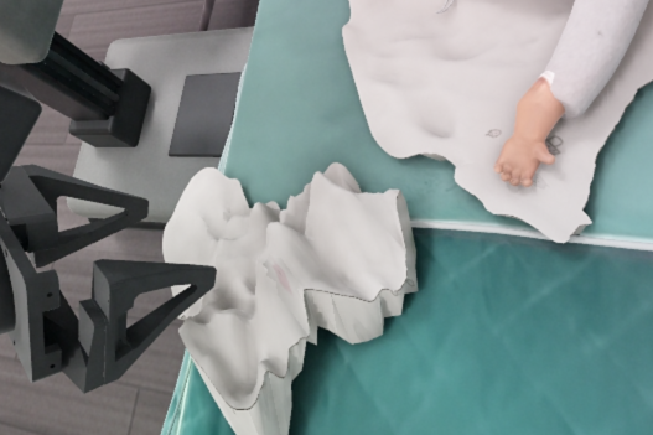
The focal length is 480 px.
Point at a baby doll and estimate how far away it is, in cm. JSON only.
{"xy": [615, 26], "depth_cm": 30.6}
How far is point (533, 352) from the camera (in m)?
0.319
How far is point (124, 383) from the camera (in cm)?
115.6
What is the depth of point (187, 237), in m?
0.423
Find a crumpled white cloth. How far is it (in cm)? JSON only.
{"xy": [337, 254], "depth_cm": 34.4}
